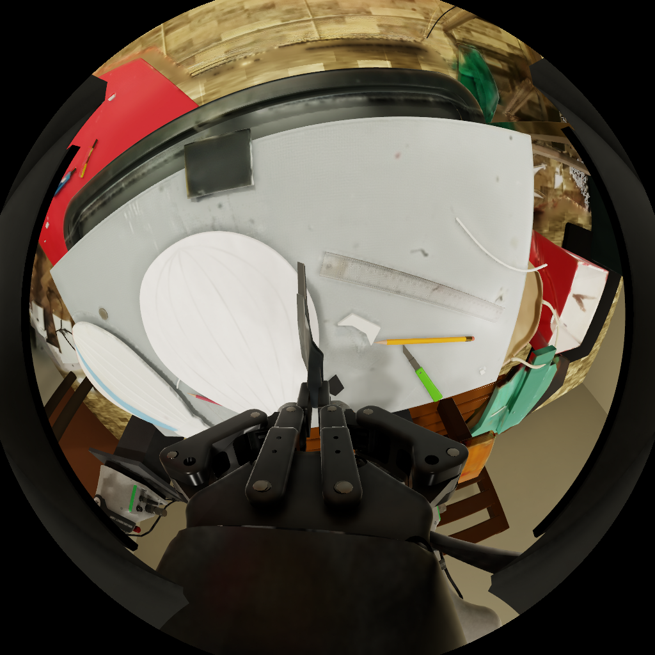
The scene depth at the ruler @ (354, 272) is 0.277 meters.
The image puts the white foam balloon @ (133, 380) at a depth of 0.330 meters.
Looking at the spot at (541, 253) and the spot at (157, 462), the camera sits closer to the spot at (157, 462).
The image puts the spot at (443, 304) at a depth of 0.309 meters.
